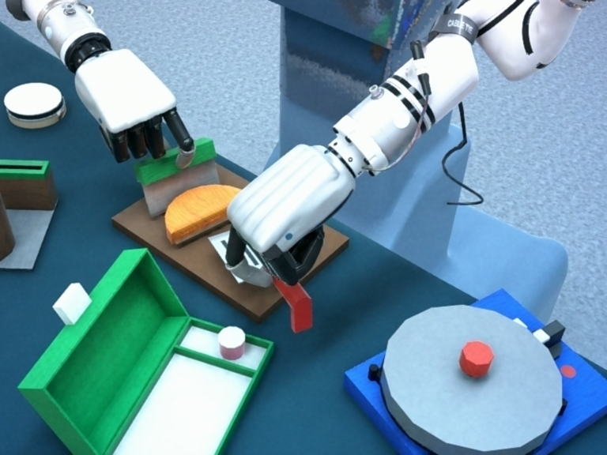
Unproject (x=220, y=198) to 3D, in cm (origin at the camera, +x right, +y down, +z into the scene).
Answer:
(-9.6, -3.3, 87.5)

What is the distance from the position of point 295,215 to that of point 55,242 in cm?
37.5

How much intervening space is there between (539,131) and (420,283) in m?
1.671

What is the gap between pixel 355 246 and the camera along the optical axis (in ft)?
2.899

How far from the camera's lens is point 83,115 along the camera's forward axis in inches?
41.68

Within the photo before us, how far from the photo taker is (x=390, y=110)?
63.8cm

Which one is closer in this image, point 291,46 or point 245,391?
point 245,391

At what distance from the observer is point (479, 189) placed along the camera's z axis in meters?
2.137

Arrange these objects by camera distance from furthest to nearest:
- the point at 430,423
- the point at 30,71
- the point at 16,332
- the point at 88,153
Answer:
the point at 30,71 > the point at 88,153 > the point at 16,332 > the point at 430,423

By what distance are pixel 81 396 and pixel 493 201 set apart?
1.612 meters

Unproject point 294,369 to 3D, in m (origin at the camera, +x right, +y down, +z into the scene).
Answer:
(-0.009, 0.140, 0.751)

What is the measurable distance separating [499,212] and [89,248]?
1.435 metres

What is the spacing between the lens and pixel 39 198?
88.9 cm

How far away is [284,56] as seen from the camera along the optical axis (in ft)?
3.479

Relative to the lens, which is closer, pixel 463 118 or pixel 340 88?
pixel 463 118

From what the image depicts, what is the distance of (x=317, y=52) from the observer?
101.6cm

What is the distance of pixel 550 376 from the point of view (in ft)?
2.241
